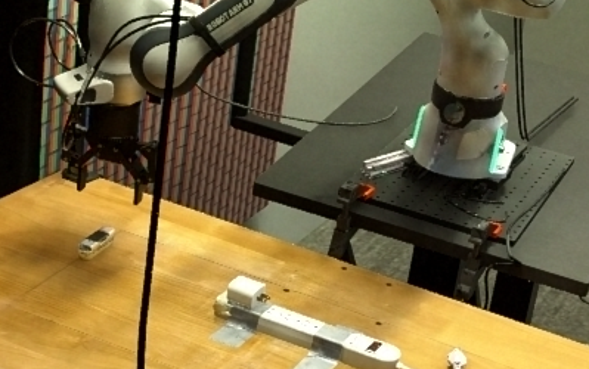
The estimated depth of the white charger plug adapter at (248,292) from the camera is 2.02 m.
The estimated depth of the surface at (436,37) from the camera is 3.23 m.
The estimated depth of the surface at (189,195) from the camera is 3.18 m.
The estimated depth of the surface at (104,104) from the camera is 2.05 m.
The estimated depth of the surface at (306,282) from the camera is 2.19 m.
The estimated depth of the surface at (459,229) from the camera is 2.27 m.
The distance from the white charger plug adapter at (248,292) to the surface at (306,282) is 0.19 m.
